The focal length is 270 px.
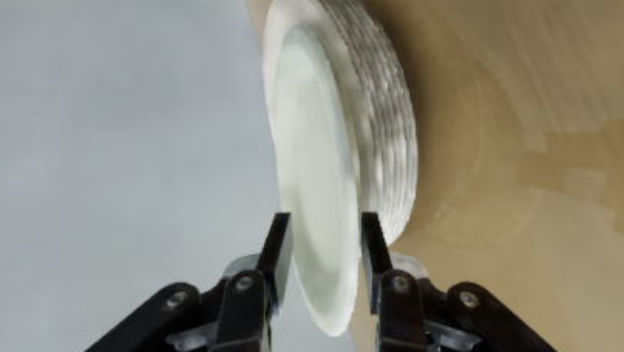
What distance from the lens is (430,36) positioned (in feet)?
0.432

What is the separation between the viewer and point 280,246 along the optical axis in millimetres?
106

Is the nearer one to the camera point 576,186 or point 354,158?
point 576,186

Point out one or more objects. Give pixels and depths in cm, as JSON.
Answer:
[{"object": "plate", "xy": [318, 124], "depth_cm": 19.6}]

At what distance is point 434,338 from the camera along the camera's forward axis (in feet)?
0.262

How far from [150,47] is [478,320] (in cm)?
56.1

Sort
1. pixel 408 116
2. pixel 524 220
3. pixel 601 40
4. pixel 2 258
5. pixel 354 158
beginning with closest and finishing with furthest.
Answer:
pixel 601 40, pixel 524 220, pixel 408 116, pixel 354 158, pixel 2 258

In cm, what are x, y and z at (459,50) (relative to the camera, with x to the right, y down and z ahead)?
(7.1, -6.1, 11.9)

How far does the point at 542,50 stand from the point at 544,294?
0.342 feet

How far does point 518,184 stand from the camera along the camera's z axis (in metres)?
0.112

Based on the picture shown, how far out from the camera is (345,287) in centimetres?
13.1

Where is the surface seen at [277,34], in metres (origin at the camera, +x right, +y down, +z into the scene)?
(-0.029, -0.128, 0.234)

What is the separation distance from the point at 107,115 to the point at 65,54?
0.113 metres

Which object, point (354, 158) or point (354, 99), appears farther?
point (354, 158)

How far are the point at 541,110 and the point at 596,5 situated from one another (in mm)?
35

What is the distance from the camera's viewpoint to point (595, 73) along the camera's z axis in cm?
7.7

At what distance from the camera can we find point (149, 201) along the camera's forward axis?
0.415 metres

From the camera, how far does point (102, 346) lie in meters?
0.072
